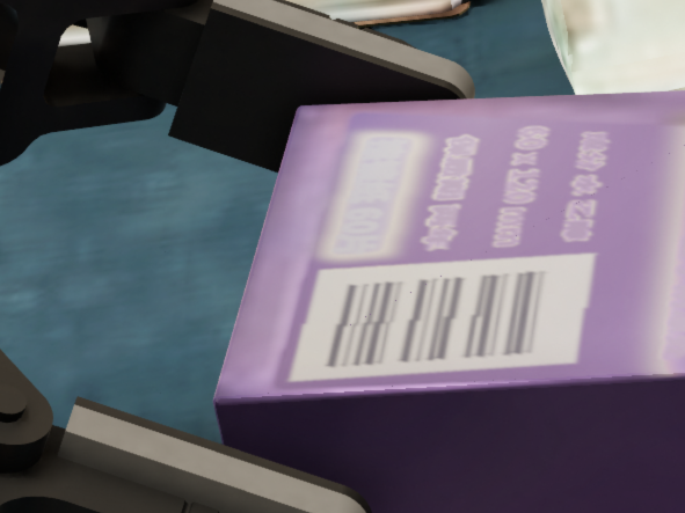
Find the distance between pixel [143, 412] and the camera. Reply in plain English.
Answer:
Close to 66.9 cm.
Please give distance of pixel [269, 379] from pixel [649, 132]. Reply in plain English.
Answer:
approx 6.7 cm
Q: distance between pixel [507, 12] and pixel [2, 34]? Reply in plain English.
Answer:
Straight line: 21.8 cm.
Is the camera more than 30 cm away from pixel [649, 132]? (Y/N)
Answer:
Y
Under 100 cm from the camera, pixel [487, 317]? (Y/N)
Answer:
Y
How far away from the viewer does pixel [507, 12] sit? Reply in plain English.
Answer:
I'd say 75.0 cm.
Estimate how far from the lens pixel [240, 284] is. Reply in plain English.
Answer:
Looks like 69.4 cm.
I want to know how far pixel [269, 379] is from the camera. Reply in plain English.
Answer:
It's 50.2 cm away.
